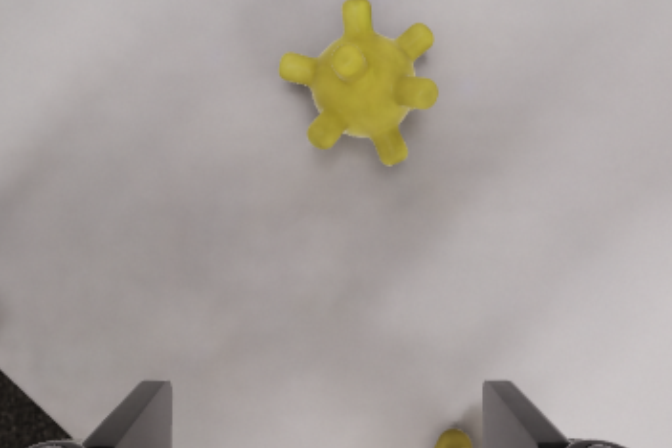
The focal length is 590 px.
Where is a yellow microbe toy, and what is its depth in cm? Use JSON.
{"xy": [347, 73], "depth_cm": 23.5}
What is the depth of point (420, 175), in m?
0.30
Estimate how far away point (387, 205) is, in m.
0.30
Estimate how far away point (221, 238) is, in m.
0.30
